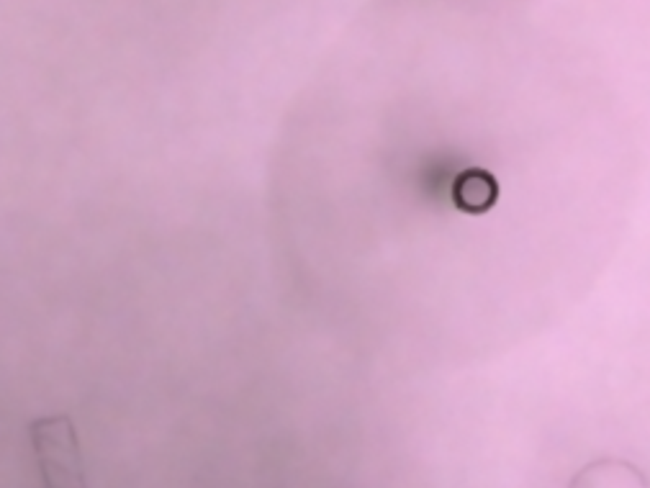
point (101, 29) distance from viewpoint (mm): 172
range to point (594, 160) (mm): 173
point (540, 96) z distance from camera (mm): 173
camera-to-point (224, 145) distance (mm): 173
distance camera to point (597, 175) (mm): 174
